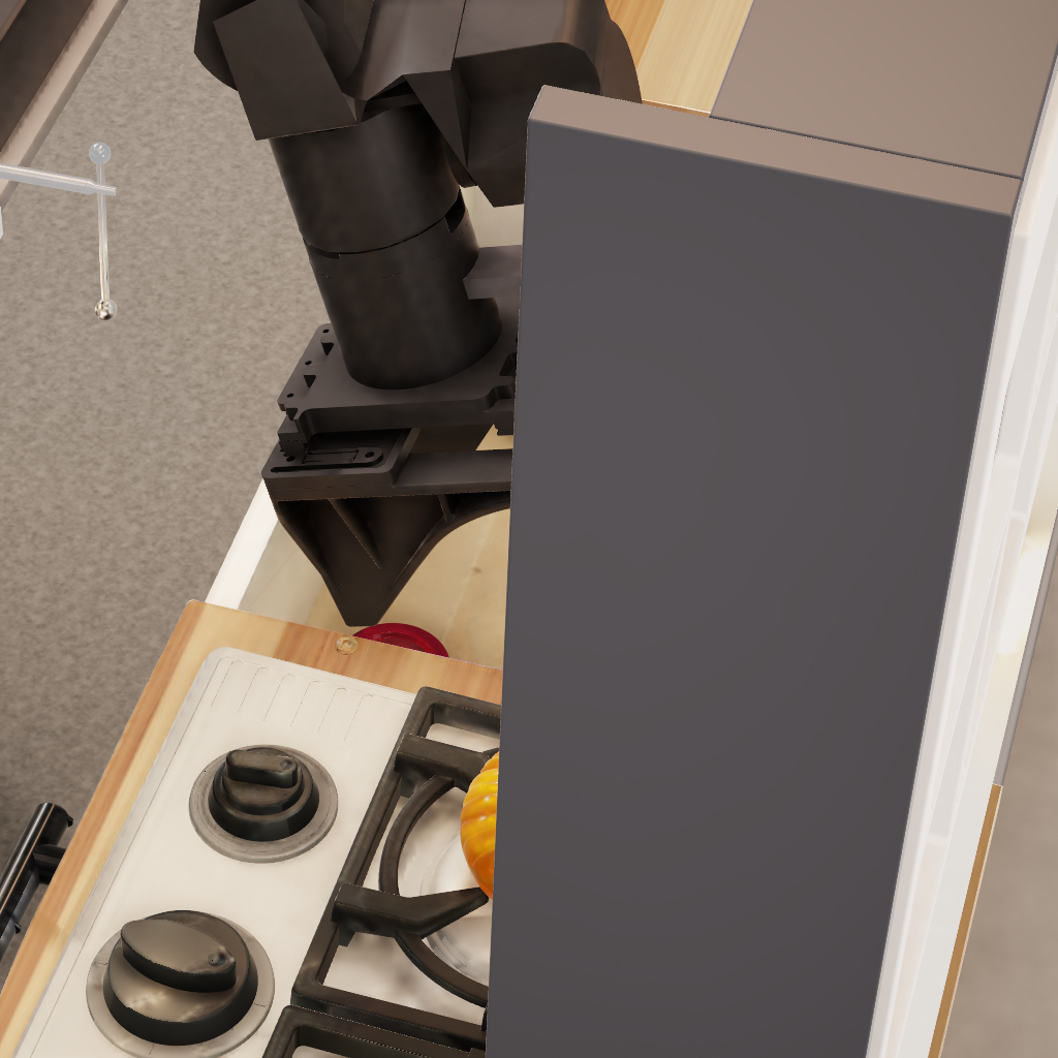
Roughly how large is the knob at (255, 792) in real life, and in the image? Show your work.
True size ≈ 3.5 cm
Edge pixels: (214, 778), (315, 812)
Size in pixels = √((315 - 214)² + (812 - 778)²) = 107 px
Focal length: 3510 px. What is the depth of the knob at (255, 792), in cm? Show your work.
Depth = focal length · true size / size in pixels = 3510 · 3.5 / 107 = 114.8 cm
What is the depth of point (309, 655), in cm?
122.0
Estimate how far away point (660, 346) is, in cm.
62.9
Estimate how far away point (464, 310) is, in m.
1.20
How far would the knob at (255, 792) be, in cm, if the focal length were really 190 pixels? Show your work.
Depth = focal length · true size / size in pixels = 190 · 3.5 / 107 = 6.2 cm
